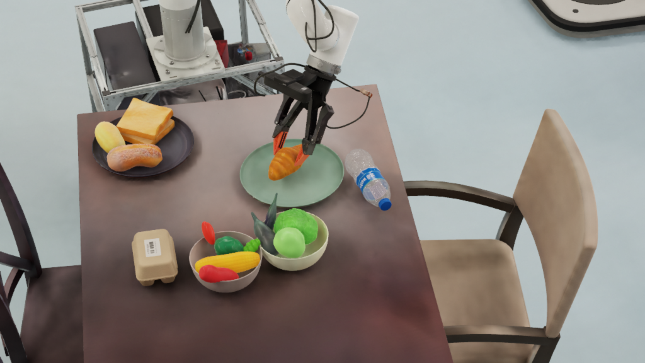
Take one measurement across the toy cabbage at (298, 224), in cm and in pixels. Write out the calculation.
Real span ~ 10.1 cm
Opposite edges: (277, 217), (317, 232)
Apparent span = sqrt((317 - 277)**2 + (232 - 217)**2) = 43 px
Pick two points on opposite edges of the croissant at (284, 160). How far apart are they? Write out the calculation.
Real span ~ 7.2 cm
Opposite edges: (282, 148), (287, 175)
Apparent span = sqrt((287 - 282)**2 + (175 - 148)**2) = 27 px
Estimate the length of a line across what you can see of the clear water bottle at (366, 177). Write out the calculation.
Real span ~ 6.7 cm
Opposite edges: (356, 184), (379, 169)
Apparent span = sqrt((379 - 356)**2 + (184 - 169)**2) = 27 px
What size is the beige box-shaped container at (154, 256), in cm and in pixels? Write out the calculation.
Real span ~ 9.8 cm
Opposite edges: (134, 260), (175, 254)
Apparent span = sqrt((175 - 134)**2 + (260 - 254)**2) = 41 px
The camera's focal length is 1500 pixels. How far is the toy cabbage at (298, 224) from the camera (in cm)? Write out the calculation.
Distance from the camera = focal length * real span / apparent span = 1500 * 10.1 / 43 = 352.3 cm
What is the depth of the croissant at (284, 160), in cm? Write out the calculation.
Distance from the camera = focal length * real span / apparent span = 1500 * 7.2 / 27 = 400.0 cm
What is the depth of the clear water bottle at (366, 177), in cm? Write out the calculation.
Distance from the camera = focal length * real span / apparent span = 1500 * 6.7 / 27 = 372.2 cm
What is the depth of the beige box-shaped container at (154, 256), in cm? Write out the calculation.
Distance from the camera = focal length * real span / apparent span = 1500 * 9.8 / 41 = 358.5 cm
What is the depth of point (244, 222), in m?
3.661
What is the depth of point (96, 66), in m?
4.482
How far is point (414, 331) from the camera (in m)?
3.376
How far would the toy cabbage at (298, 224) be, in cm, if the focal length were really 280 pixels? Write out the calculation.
Distance from the camera = focal length * real span / apparent span = 280 * 10.1 / 43 = 65.8 cm
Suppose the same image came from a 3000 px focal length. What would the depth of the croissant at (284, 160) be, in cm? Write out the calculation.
Distance from the camera = focal length * real span / apparent span = 3000 * 7.2 / 27 = 800.0 cm
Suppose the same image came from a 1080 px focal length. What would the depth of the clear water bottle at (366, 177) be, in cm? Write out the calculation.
Distance from the camera = focal length * real span / apparent span = 1080 * 6.7 / 27 = 268.0 cm
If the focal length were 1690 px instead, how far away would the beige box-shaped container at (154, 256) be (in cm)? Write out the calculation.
Distance from the camera = focal length * real span / apparent span = 1690 * 9.8 / 41 = 404.0 cm
